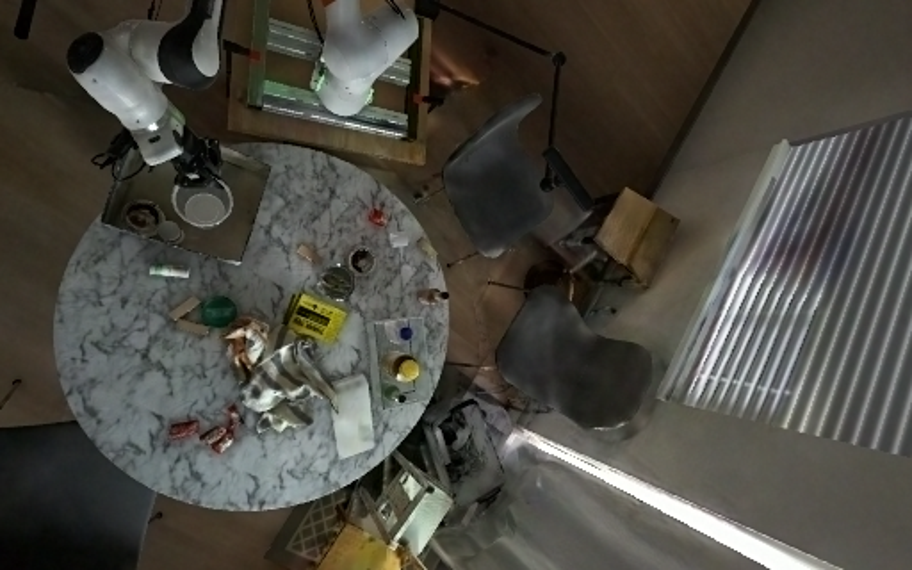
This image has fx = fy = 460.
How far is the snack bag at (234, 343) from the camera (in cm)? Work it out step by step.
True span: about 11.5 cm
Endpoints: (219, 336), (259, 356)
Span in pixels = sqrt((259 - 219)^2 + (356 - 336)^2) = 45 px
Depth = focal length * true span / span in pixels = 460 * 11.5 / 45 = 117.6 cm
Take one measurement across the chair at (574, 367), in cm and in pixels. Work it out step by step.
True span: about 62.5 cm
Endpoints: (506, 330), (641, 405)
Span in pixels = sqrt((641 - 506)^2 + (405 - 330)^2) = 154 px
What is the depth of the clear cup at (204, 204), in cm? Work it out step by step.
True span: about 12.5 cm
Endpoints: (176, 210), (232, 200)
Span in pixels = sqrt((232 - 176)^2 + (210 - 200)^2) = 57 px
Depth = focal length * true span / span in pixels = 460 * 12.5 / 57 = 100.9 cm
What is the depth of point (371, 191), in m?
1.453
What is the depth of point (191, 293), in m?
1.229
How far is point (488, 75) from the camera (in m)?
2.523
